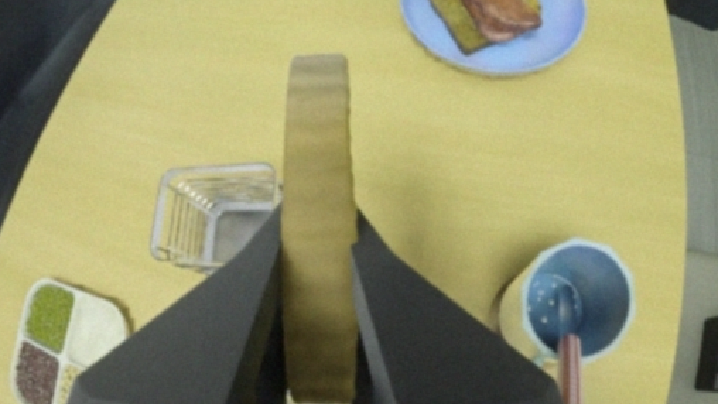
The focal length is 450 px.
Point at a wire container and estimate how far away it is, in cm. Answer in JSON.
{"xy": [219, 249], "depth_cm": 42.6}
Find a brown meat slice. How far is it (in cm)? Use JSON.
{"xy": [495, 33], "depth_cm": 42.7}
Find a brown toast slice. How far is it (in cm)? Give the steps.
Position in the image: (320, 266)
Edge pixels: (281, 230), (356, 229)
Size in pixels = sqrt((356 - 281)^2 + (230 - 229)^2) = 75 px
Real size ≈ 1.4 cm
Depth = focal length * real size / size in pixels = 450 * 1.4 / 75 = 8.4 cm
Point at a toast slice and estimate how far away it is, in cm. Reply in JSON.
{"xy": [458, 26], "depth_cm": 45.7}
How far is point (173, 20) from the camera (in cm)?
59.6
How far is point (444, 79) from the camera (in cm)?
45.6
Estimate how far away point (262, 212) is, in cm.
43.3
